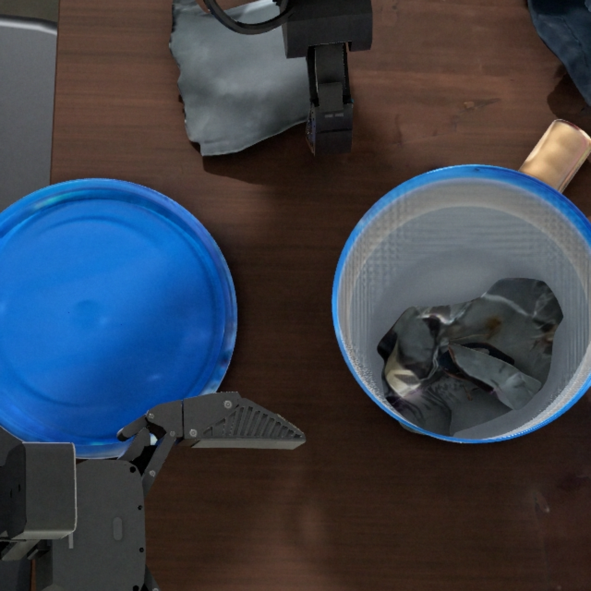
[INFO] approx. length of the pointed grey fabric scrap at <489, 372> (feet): 0.2
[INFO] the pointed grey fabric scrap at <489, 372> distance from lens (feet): 4.9
